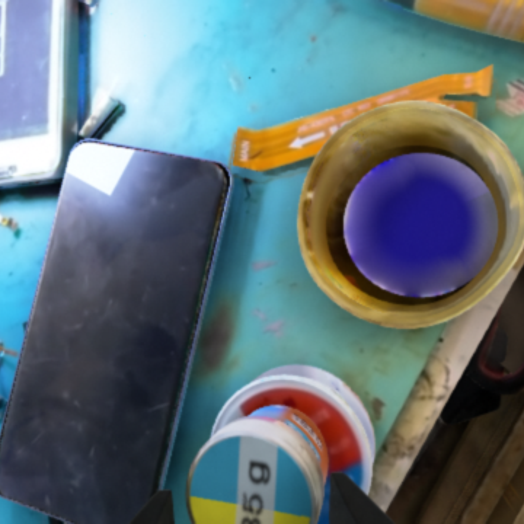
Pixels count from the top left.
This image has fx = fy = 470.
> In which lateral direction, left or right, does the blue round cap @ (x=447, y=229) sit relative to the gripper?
Right.
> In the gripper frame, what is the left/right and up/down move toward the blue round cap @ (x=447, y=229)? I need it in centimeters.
6.5 cm to the right, 4.7 cm up.
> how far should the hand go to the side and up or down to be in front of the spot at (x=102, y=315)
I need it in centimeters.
6.2 cm to the left, 0.3 cm up.
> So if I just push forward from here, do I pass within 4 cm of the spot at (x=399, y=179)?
No.
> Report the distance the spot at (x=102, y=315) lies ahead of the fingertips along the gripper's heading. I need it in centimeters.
10.2 cm.
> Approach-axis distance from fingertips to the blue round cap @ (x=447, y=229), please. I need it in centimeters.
6.6 cm.
